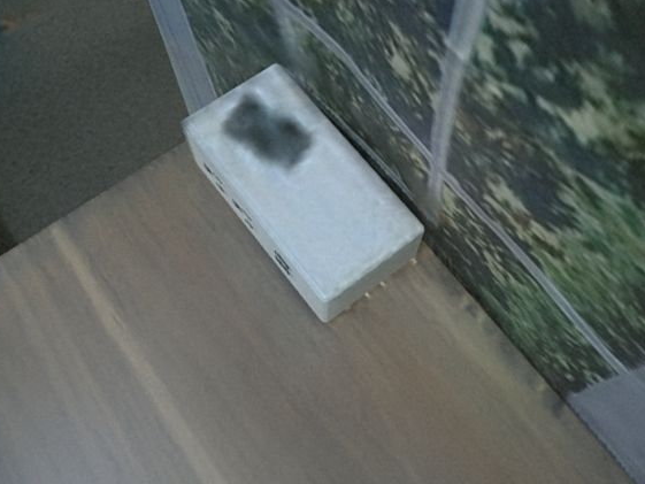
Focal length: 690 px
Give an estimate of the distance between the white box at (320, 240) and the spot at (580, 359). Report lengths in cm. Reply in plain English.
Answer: Just about 14.7 centimetres.
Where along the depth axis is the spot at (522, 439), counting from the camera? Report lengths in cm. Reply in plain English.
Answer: Around 38.2 centimetres.
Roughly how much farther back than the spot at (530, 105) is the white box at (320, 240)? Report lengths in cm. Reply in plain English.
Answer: It's 14.5 centimetres deeper.
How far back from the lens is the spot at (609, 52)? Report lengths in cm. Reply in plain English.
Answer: It's 18.1 centimetres away.
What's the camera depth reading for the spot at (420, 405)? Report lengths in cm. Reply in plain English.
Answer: The spot at (420, 405) sits about 39.0 centimetres away.
